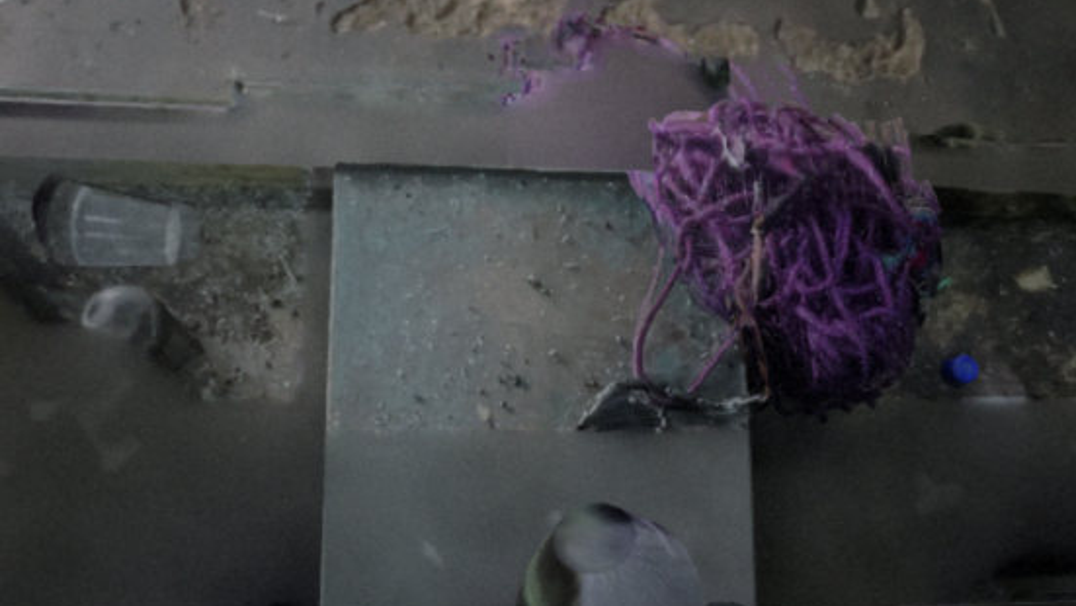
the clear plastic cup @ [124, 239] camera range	0.750 m
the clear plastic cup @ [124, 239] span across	0.061 m
